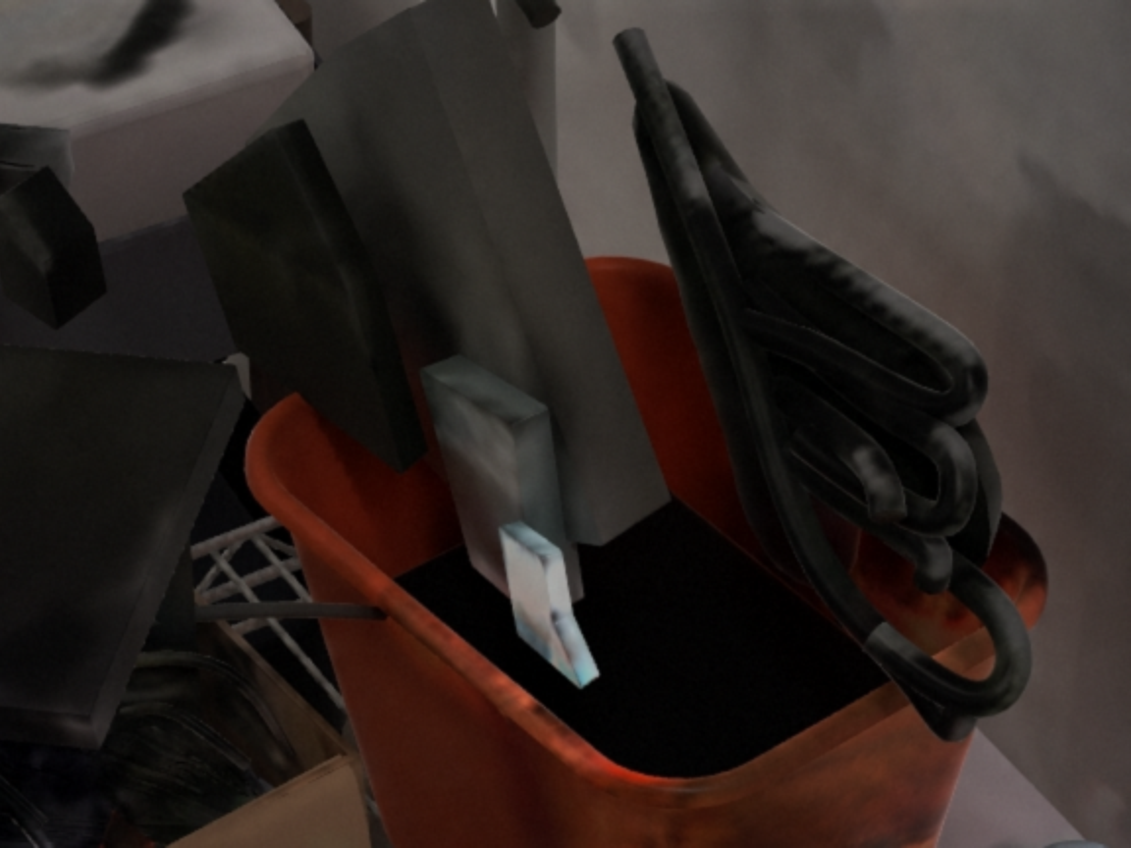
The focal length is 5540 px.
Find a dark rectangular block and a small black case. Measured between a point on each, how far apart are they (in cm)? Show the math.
Dark rectangular block: pixel (275, 256), depth ≈ 214.0 cm
Small black case: pixel (52, 226), depth ≈ 216.8 cm
Offset across the image ≈ 8.9 cm
Depth offset = 216.8 - 214.0 = 2.8 cm
Straight-line distance = √(offset across the image² + depth offset²) = √(8.9² + 2.8²) = 9.3 cm
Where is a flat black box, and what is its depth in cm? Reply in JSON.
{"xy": [42, 589], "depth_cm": 197.4}
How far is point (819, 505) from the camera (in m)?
2.080
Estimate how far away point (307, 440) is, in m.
2.170
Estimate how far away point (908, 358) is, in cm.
200.4
